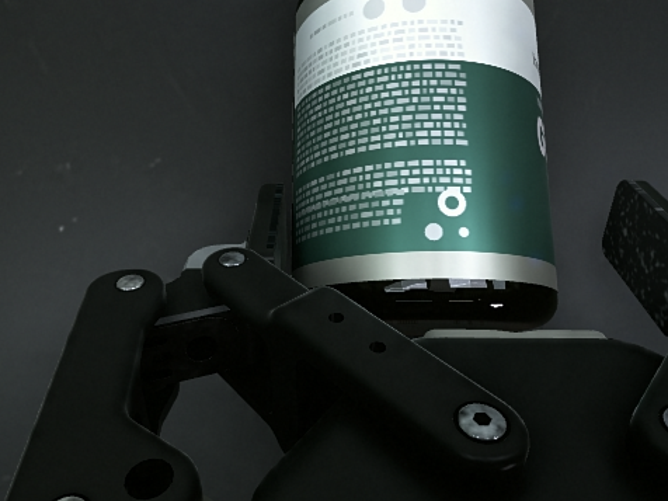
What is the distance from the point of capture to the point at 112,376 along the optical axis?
0.09m

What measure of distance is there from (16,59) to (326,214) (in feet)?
0.44

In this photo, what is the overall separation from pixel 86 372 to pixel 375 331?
0.143ft

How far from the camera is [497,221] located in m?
0.12

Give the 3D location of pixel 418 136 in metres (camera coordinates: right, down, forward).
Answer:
(0.017, -0.024, 0.123)

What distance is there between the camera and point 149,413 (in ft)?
0.37

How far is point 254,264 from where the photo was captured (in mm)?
112

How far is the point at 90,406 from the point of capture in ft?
0.27

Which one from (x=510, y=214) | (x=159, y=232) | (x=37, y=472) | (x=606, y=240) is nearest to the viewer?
(x=37, y=472)

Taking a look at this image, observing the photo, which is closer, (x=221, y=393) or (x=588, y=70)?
(x=221, y=393)

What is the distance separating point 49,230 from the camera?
18.3cm

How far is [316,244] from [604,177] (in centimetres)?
10.8

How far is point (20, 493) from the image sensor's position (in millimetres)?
71

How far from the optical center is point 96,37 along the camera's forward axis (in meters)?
0.20

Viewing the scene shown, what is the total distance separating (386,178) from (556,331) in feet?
0.14

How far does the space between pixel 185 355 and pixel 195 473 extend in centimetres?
4.1

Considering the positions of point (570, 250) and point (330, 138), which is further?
point (570, 250)

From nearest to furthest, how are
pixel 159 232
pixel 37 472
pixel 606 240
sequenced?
pixel 37 472, pixel 606 240, pixel 159 232

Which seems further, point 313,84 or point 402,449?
point 313,84

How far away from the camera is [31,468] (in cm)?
7.4

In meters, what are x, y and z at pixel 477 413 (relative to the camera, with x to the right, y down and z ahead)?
(0.018, 0.020, 0.076)

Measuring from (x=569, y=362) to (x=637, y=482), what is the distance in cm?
2.2

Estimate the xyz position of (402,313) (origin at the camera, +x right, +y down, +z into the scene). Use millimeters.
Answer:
(13, 13, 120)
